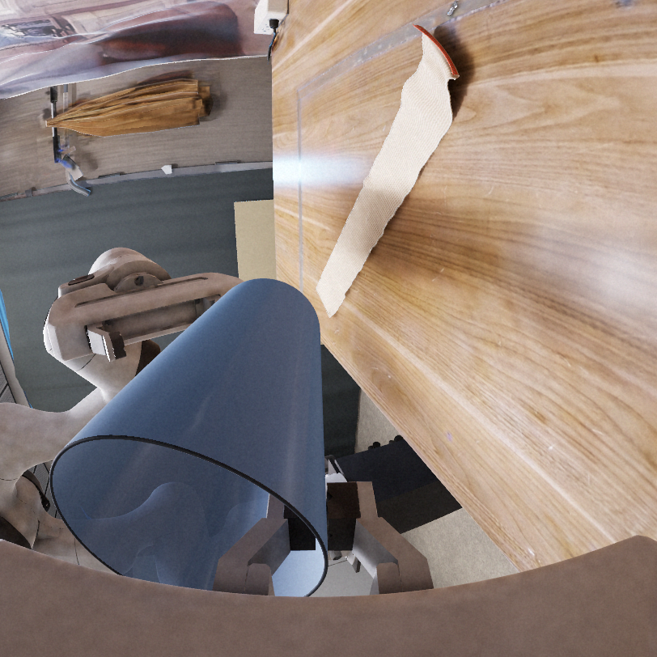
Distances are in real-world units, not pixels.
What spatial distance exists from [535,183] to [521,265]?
0.061m

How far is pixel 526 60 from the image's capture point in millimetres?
196

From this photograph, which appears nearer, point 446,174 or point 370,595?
point 370,595

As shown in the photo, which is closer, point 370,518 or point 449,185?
point 370,518

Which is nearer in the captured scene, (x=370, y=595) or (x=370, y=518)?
(x=370, y=595)

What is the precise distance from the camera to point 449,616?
6.2 cm

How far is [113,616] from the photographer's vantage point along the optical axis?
0.057 meters

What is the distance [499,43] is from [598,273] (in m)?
0.185

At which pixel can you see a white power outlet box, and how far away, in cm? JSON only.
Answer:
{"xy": [274, 4], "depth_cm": 57.6}

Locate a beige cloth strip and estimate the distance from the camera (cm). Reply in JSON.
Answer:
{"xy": [432, 94], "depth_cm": 29.8}

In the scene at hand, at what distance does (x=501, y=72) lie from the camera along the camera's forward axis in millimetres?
221

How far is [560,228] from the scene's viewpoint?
21.4 centimetres

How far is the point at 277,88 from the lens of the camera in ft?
2.432

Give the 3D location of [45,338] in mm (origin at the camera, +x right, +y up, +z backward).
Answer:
(-345, -13, -377)

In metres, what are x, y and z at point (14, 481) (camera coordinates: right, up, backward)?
(-0.472, -0.235, -0.404)

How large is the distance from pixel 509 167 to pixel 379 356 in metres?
0.306

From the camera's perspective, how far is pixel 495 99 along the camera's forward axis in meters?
0.235

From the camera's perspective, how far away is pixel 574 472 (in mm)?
220

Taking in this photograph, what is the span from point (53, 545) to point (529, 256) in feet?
2.544
